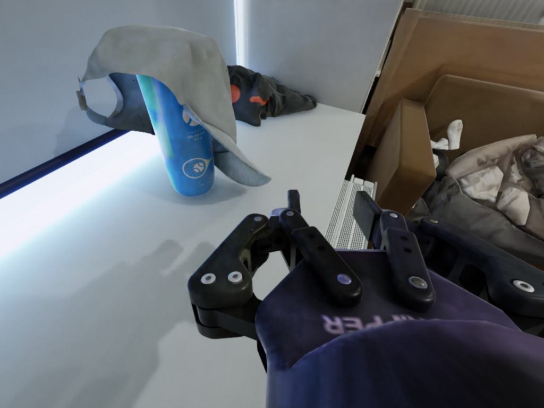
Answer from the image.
Q: is the camera less than 500 millimeters away from the grey cap at (188, 68)
[A] No
[B] Yes
A: B
Q: Does the point at (216, 79) sit beyond the 400 millimeters mark from the camera?
[A] No
[B] Yes
A: A
Q: Need depth of the point at (413, 294) from the camera.
[A] 71 millimeters
[B] 33 millimeters
A: A
Q: Which is further off, the point at (437, 331) or the point at (179, 90)?
[A] the point at (179, 90)
[B] the point at (437, 331)
A: A
Q: How far does the point at (266, 118) lie from the point of view of this shot?
[A] 597 millimeters
[B] 328 millimeters
[C] 180 millimeters
A: A
Q: please estimate depth for the point at (367, 132)
[A] 1280 millimeters
[B] 798 millimeters
A: A
Q: Say the depth of the point at (178, 164).
[A] 507 millimeters
[B] 312 millimeters
A: B
